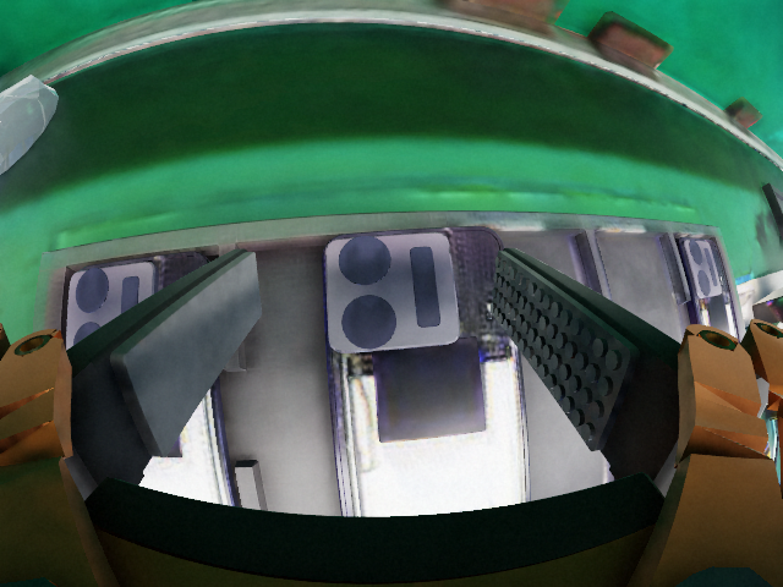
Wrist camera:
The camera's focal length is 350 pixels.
The phone near column 697, row 265 — depth? Roughly is fine.
=> 7 inches
Operator check: the spot at pixel column 340, row 91 left or right of TCP?
=> left
Give me the in-plane correction for aiming the gripper at the spot at pixel column 710, row 214. Roughly is fine.
=> right: 15 inches and up: 1 inch
how far is the hand from the spot at pixel column 536, row 395 at the finger tips
Roughly is fine.
=> 4 inches
Going 2 inches along the direction the fingers point: short of the spot at pixel column 340, row 91 still?
=> yep
